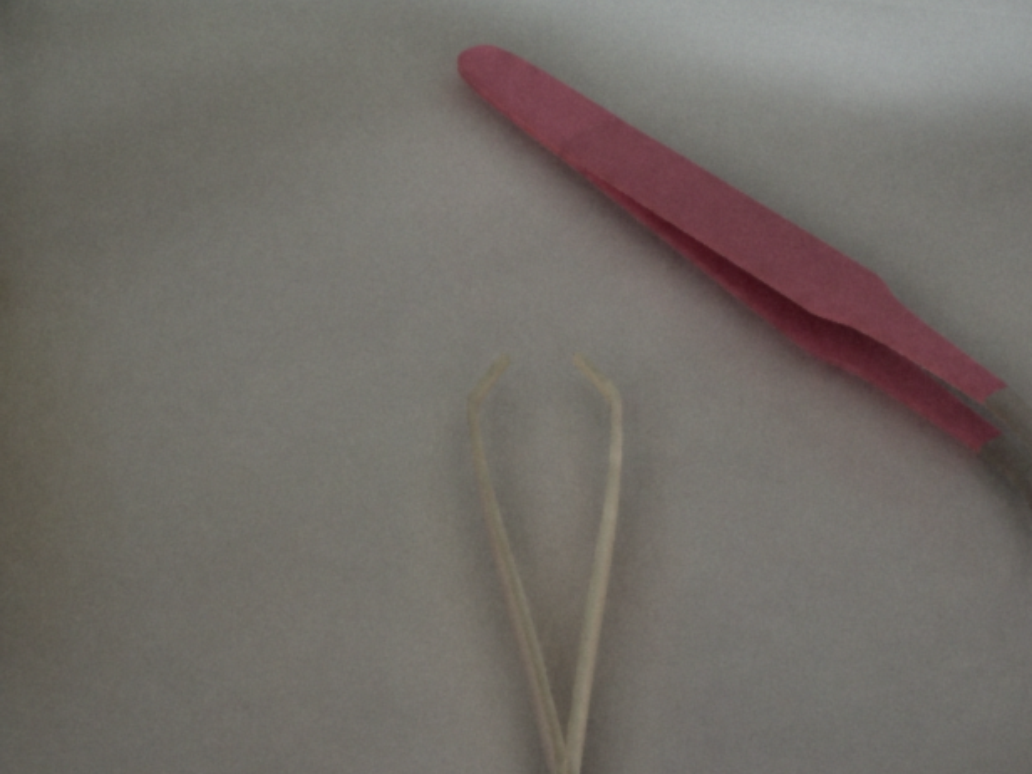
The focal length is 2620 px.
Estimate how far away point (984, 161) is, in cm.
33.1
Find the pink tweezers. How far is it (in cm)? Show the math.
Position in the image: (645, 170)
Opposite edges: (753, 309), (814, 236)
Size in the image = √((814 − 753)² + (309 − 236)²) = 95 px
True size ≈ 1.1 cm
Distance from the camera = focal length × true size / size in the image = 2620 × 1.1 / 95 = 30.3 cm
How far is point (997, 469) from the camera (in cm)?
28.6
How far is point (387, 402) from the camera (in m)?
0.29
